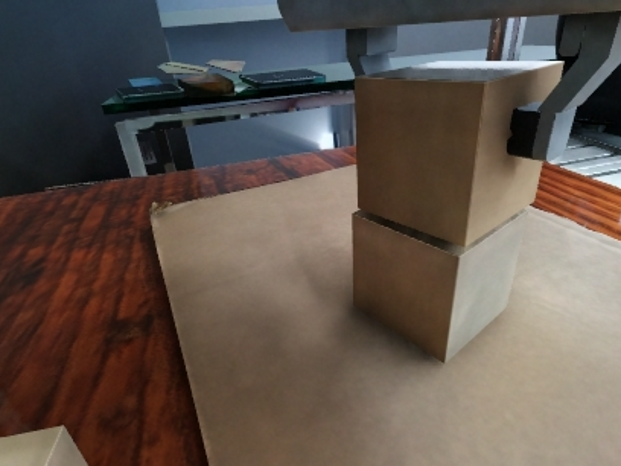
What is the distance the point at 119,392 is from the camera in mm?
187

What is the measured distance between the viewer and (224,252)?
11.03 inches

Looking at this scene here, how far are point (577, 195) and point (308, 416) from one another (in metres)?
0.32

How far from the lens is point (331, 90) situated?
119.1 centimetres

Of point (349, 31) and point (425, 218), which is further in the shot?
point (349, 31)

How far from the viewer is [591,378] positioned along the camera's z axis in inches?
6.46

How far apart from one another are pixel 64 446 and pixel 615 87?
0.61m

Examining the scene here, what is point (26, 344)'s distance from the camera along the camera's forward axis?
22.3cm

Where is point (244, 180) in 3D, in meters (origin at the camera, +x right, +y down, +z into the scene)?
(-0.077, -0.060, 0.444)

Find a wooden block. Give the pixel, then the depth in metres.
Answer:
(452, 113), 0.133 metres

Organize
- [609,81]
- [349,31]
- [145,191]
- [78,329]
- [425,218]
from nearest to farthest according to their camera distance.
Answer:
1. [425,218]
2. [349,31]
3. [78,329]
4. [145,191]
5. [609,81]

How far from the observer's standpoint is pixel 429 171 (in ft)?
0.49

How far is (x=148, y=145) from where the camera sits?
1.20 metres

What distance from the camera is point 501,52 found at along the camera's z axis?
0.50 m

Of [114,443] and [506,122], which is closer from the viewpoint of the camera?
[506,122]

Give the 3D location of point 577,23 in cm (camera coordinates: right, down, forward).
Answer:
(7.9, -6.2, 11.3)

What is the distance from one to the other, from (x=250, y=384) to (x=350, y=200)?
8.15 inches

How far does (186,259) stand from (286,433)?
0.16 meters
